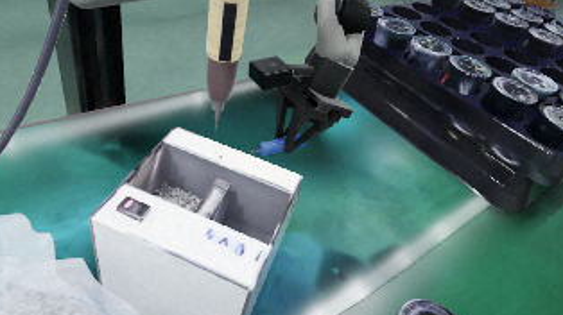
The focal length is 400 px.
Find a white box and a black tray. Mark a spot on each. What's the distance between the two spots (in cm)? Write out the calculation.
White box: pixel (198, 294), depth ≈ 31.8 cm
Black tray: pixel (470, 160), depth ≈ 66.5 cm
Gap in the image plane ≈ 42.4 cm
Depth gap = 66.5 - 31.8 = 34.7 cm
Straight-line distance = √(gap in the image plane² + depth gap²) = √(42.4² + 34.7²) = 54.8 cm
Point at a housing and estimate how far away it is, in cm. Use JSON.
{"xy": [551, 129], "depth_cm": 58.8}
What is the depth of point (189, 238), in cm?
31.1
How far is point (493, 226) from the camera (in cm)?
61.2
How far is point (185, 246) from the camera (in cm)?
30.6
